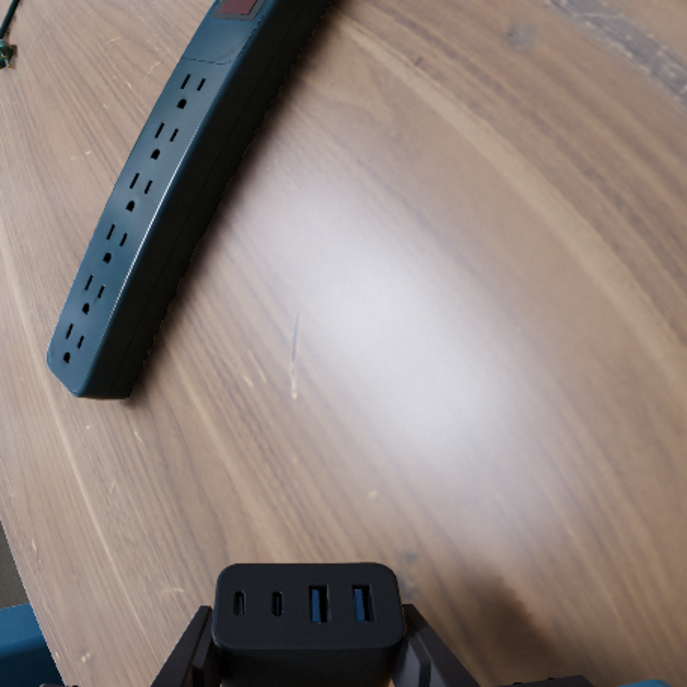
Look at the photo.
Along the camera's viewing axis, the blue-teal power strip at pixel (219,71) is 24 centimetres out.
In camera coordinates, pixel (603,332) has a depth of 19 centimetres.
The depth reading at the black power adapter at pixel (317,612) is 14 centimetres.
